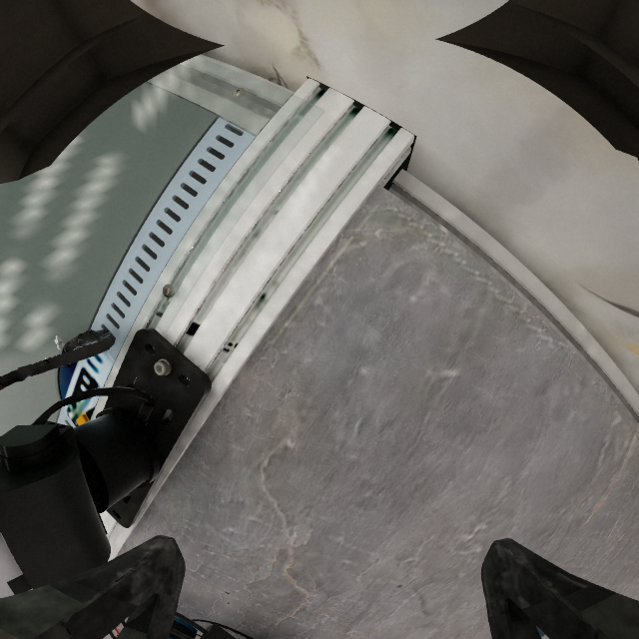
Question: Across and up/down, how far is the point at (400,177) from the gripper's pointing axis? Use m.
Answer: right 0.048m; up 0.145m

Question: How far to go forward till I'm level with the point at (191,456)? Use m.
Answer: approximately 0.137m

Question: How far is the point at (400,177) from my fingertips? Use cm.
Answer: approximately 24.2cm

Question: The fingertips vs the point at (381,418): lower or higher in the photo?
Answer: lower

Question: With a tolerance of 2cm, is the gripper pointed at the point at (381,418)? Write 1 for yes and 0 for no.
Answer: 0

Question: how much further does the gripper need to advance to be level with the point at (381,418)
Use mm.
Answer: approximately 130mm

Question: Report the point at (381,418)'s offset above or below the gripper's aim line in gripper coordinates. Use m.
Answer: down 0.020m

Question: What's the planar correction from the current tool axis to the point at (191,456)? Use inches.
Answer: left 4.4in; down 2.6in

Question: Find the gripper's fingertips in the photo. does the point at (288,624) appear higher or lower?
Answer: lower

